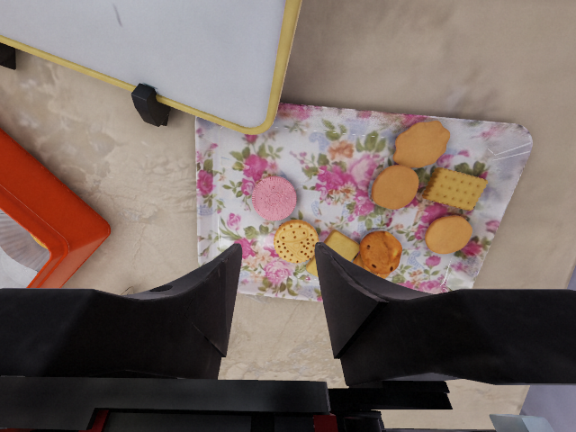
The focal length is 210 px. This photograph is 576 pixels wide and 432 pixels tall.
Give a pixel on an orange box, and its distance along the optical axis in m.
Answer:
(51, 199), 0.187 m

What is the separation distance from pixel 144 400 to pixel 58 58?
0.259 meters

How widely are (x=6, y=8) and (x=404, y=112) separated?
311mm

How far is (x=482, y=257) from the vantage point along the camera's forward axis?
22.5cm

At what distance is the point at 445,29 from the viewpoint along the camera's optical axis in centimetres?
18.2

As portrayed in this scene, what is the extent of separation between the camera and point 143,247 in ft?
0.760

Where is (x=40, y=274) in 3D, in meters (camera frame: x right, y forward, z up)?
(-0.227, 0.170, -0.053)

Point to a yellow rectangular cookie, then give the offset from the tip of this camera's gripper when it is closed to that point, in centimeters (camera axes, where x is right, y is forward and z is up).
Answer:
(448, 188), offset (16.0, 6.6, 4.3)

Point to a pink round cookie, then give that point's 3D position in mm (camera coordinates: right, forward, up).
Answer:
[275, 192], at (-15, 204, 24)

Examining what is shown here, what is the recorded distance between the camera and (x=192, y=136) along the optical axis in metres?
0.199

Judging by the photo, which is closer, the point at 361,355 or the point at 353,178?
the point at 361,355

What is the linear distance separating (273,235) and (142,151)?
0.162 meters

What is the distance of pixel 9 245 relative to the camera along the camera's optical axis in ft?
0.644

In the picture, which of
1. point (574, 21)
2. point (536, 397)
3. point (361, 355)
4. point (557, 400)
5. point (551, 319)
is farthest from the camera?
point (536, 397)

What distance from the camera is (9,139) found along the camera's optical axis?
190mm

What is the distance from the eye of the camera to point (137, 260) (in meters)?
0.236

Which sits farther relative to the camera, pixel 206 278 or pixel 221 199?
pixel 221 199

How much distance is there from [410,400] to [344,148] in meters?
0.185

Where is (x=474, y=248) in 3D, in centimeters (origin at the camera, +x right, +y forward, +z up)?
(19.0, 22.8, -3.4)

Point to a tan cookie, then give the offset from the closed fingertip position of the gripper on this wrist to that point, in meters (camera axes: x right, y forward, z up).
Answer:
(414,154), offset (0.122, 0.054, 0.073)

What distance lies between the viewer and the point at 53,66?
177 millimetres
